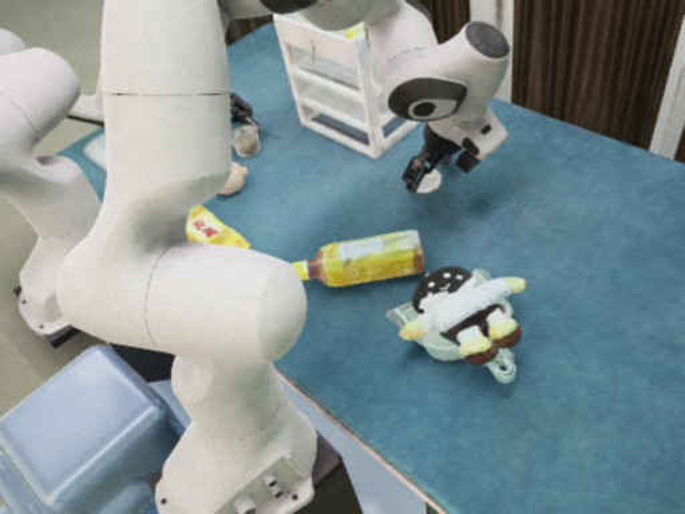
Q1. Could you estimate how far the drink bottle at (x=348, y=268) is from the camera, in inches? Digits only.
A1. 40.6

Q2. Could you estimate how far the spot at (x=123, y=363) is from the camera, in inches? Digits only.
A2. 40.4

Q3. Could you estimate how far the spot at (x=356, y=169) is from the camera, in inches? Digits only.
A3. 49.9

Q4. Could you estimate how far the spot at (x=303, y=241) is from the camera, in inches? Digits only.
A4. 45.7

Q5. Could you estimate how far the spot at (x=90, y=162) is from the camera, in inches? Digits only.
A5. 56.6

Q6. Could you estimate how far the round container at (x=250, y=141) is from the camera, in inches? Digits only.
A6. 52.1

